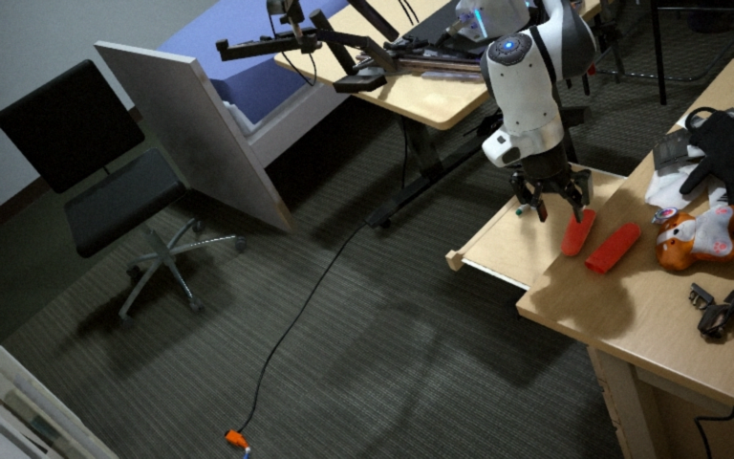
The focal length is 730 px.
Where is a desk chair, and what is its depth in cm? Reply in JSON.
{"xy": [144, 187], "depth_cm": 286.2}
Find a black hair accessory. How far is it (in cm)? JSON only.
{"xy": [719, 314], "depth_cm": 108.4}
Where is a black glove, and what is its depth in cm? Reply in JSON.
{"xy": [717, 160], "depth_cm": 128.7}
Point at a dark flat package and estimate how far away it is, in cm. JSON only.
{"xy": [665, 153], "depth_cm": 139.8}
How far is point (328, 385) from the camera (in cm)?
238.1
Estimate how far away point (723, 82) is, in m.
1.505
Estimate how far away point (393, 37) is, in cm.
192.8
